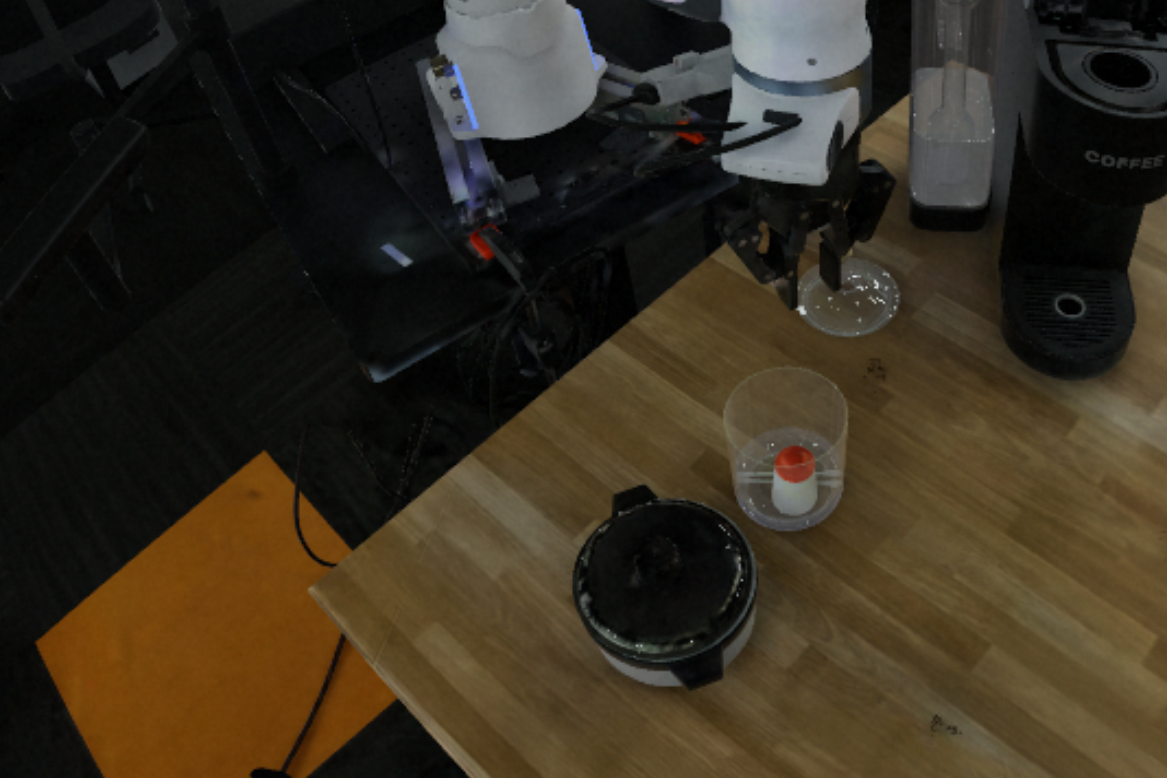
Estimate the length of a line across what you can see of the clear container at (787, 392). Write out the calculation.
Physical span: about 12.2 cm
Endpoints: (785, 367), (785, 531)
Span in pixels = 531 - 367 = 164 px
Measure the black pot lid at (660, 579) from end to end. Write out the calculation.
Physical span: about 12.1 cm
Endpoints: (572, 579), (751, 579)
Span in pixels = 751 - 572 = 179 px
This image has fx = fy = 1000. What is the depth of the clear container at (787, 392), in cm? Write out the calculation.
Depth = focal length * physical span / span in pixels = 1000 * 12.2 / 164 = 74.4 cm
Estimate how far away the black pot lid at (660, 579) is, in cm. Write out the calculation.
Depth = focal length * physical span / span in pixels = 1000 * 12.1 / 179 = 67.6 cm
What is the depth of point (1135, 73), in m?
0.62
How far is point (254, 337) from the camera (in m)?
2.08
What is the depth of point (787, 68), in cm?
56.2
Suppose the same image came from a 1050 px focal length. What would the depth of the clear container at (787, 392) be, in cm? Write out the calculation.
Depth = focal length * physical span / span in pixels = 1050 * 12.2 / 164 = 78.1 cm
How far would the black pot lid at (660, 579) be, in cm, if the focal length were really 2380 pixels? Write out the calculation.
Depth = focal length * physical span / span in pixels = 2380 * 12.1 / 179 = 160.9 cm
